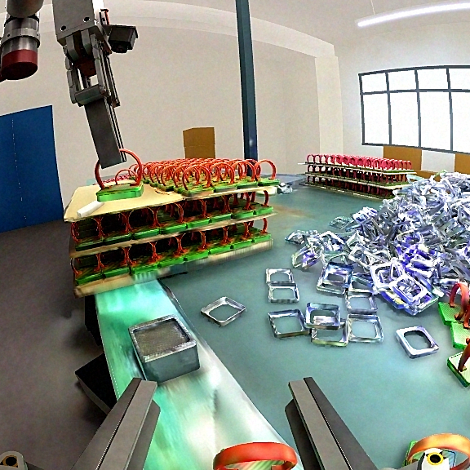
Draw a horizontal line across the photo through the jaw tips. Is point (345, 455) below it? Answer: Yep.
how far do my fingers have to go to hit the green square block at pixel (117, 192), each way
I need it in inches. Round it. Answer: Left by 4 in, up by 4 in, forward by 5 in.
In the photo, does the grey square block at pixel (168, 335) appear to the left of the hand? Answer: Yep.
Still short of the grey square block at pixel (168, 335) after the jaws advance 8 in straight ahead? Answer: Nope.
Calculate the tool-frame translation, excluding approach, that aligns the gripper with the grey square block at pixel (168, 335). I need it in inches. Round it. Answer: Left by 2 in, down by 1 in.
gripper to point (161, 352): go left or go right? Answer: Left.
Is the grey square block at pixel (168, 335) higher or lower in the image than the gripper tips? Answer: Higher.
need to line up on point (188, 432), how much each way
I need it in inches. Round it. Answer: Left by 1 in, down by 3 in.
